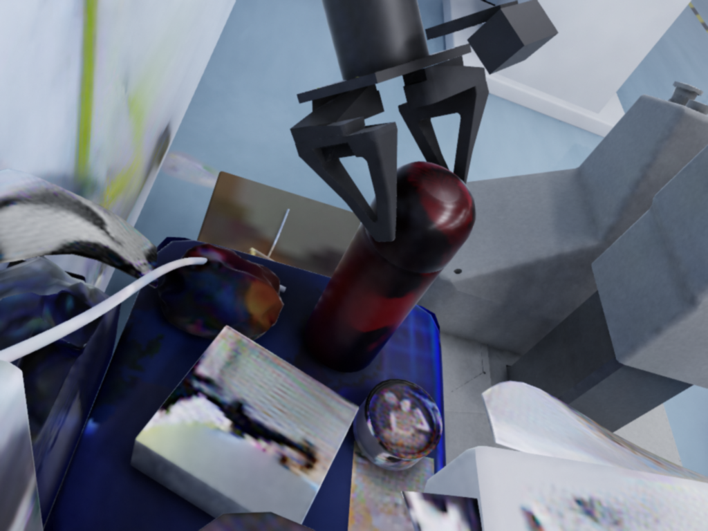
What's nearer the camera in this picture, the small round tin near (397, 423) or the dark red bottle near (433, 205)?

dark red bottle

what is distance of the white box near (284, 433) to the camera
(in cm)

41.2

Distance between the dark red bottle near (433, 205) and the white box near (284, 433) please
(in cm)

19.0

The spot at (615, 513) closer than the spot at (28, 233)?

yes

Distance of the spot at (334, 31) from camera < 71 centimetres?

yes

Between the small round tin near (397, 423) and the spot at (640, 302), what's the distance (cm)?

35.4

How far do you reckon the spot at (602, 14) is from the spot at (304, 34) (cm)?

94.1

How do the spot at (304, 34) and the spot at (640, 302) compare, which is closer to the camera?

spot at (640, 302)

